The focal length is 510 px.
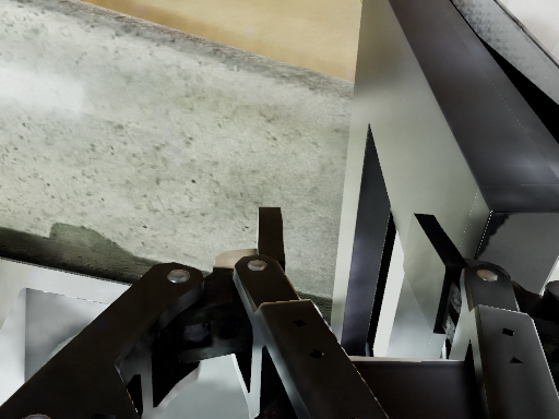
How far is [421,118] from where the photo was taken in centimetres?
20.2

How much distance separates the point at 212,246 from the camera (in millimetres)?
535

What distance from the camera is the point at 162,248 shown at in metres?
0.536

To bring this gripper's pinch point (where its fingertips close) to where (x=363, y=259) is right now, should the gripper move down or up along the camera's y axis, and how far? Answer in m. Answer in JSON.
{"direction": "down", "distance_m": 0.031}

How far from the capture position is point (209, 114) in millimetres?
433

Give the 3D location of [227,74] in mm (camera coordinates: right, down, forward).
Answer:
(-42, -109, 410)

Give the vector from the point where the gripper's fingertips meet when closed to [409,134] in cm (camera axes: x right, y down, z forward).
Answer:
(3.5, -4.1, 4.8)

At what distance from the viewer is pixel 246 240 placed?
530 millimetres

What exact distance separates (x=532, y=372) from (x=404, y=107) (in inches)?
6.36

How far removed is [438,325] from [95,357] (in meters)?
0.092

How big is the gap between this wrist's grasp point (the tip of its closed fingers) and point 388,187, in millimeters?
102

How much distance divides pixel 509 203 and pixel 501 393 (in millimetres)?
69

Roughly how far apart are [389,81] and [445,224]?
0.115 m

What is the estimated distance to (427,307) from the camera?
148mm

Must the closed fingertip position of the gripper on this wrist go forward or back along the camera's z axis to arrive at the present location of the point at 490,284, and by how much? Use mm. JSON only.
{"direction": "back", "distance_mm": 50}

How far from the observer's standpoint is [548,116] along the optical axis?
0.235 m

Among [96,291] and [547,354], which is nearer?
[547,354]

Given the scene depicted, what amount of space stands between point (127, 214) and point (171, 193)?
0.180 ft

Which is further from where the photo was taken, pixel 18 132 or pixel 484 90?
pixel 18 132

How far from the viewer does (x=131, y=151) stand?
457 millimetres

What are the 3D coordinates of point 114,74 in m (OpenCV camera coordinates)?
(-0.133, -0.108, 0.409)

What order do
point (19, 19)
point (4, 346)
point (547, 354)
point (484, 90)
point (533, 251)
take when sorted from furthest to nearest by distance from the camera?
point (4, 346) > point (19, 19) > point (484, 90) > point (533, 251) > point (547, 354)

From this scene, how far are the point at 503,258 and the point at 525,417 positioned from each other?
0.251 feet

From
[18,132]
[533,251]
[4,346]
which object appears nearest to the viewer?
[533,251]

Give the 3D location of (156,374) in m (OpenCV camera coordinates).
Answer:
(-0.029, 0.039, 0.119)

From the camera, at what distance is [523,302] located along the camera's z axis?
0.126 m
